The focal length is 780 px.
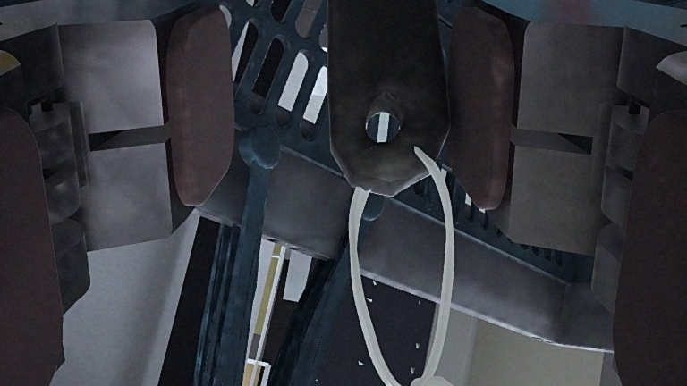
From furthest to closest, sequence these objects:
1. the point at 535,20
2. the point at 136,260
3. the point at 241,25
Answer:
1. the point at 136,260
2. the point at 241,25
3. the point at 535,20

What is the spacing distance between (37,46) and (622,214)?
7.3 cm

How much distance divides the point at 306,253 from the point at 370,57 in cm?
9.3

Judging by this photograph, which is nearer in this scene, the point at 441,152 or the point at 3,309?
the point at 3,309

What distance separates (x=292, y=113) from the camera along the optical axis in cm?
21.0

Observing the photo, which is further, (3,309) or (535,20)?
(535,20)

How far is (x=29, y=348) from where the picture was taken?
0.074m

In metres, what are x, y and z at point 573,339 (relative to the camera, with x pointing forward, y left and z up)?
(0.297, -0.088, -0.056)

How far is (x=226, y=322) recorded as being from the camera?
19.1 centimetres

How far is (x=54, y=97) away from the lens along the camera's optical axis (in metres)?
0.105

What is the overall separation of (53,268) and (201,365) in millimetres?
124

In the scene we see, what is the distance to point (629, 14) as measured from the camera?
0.111m

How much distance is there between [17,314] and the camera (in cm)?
7.2

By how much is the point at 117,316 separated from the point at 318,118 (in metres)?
0.152

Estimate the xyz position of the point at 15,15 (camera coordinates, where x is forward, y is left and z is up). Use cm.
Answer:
(10.0, 4.2, 2.3)

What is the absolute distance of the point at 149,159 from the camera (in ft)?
0.371

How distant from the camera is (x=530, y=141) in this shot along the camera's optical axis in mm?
114

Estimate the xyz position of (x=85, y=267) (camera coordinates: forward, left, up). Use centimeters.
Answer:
(10.5, 3.5, -1.0)

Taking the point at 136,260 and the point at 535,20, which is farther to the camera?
the point at 136,260

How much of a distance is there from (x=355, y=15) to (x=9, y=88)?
0.077 meters

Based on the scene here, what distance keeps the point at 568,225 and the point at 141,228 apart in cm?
6.3

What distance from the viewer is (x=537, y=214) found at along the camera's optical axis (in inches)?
4.49

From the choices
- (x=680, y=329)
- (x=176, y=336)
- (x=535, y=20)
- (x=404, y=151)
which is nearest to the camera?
(x=680, y=329)
